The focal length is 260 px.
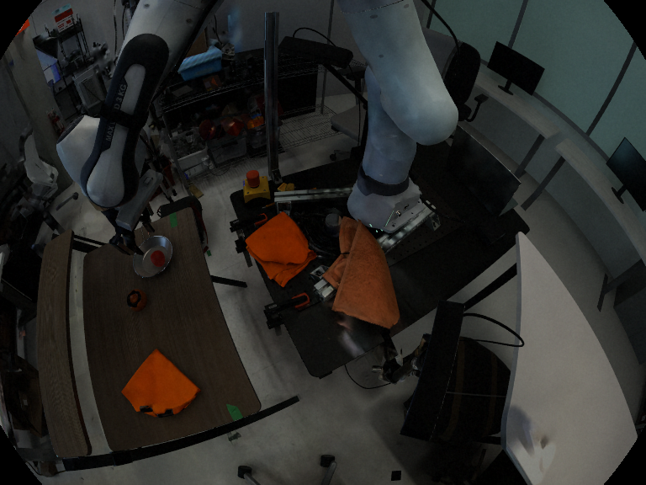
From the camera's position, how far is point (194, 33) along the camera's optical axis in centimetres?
20.6

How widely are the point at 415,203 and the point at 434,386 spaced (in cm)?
52.9

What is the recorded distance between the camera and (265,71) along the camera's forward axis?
536mm

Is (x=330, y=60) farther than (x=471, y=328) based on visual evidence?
No

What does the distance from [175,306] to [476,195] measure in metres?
1.075

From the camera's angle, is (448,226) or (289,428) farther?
(289,428)

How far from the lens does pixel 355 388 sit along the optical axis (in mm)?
1073

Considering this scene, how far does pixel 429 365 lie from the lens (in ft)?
0.822

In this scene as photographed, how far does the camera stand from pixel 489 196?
2.584 ft

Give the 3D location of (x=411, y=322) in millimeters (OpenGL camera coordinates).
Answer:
(219, -198, -583)

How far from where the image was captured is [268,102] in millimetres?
596

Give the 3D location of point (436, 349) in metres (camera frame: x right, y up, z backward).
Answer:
(0.132, -0.124, -0.258)

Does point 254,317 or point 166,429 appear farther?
point 254,317

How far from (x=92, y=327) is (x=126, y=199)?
0.512 m

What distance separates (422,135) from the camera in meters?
0.356

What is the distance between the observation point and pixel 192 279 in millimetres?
608

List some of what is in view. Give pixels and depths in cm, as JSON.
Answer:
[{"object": "orange cloth", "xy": [167, 386], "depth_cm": 43.5}, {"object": "large orange towel", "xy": [370, 295], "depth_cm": 53.9}, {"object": "clamp", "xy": [273, 308], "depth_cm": 53.5}, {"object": "yellow emergency stop box", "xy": [260, 187], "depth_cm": 71.8}]

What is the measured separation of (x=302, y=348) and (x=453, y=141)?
869 mm
